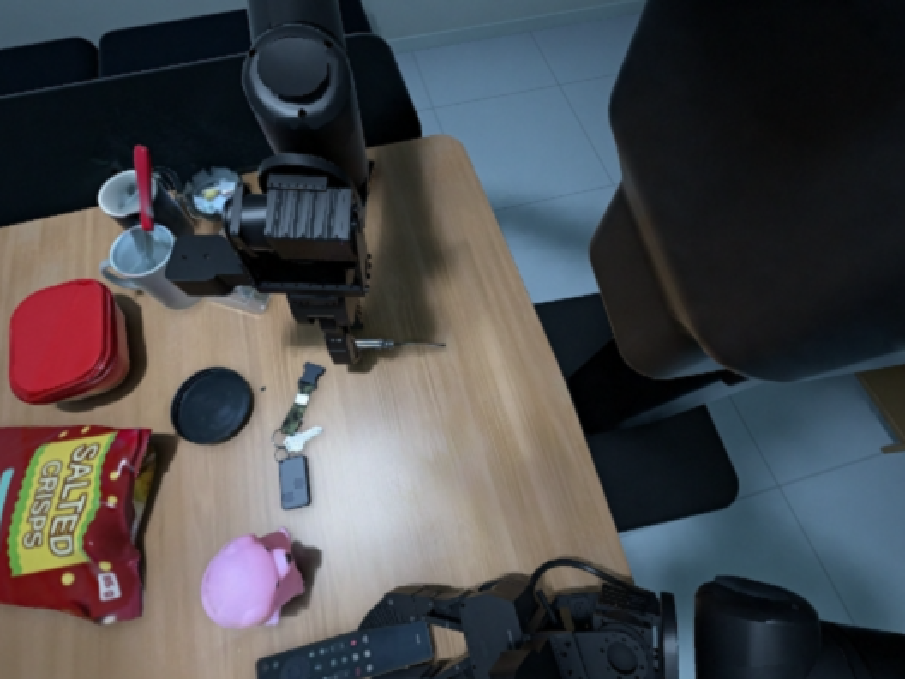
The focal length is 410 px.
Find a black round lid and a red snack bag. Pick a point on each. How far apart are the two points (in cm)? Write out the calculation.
Black round lid: at (225, 402), depth ~ 53.4 cm
Red snack bag: at (71, 528), depth ~ 43.3 cm
Offset across the image ~ 16.4 cm
Depth offset = 53.4 - 43.3 = 10.1 cm
Straight-line distance = sqrt(offset across the image**2 + depth offset**2) = sqrt(16.4**2 + 10.1**2) = 19.3 cm
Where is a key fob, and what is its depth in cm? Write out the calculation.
Position in the image: (295, 467)
Opposite edges: (283, 508), (310, 363)
Size in the image = sqrt((310 - 283)**2 + (508 - 363)**2) = 147 px
Real size ~ 18.0 cm
Depth = focal length * real size / size in the image = 410 * 18.0 / 147 = 50.2 cm
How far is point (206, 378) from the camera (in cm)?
54.6
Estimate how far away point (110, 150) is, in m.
0.74
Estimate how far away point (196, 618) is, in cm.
44.8
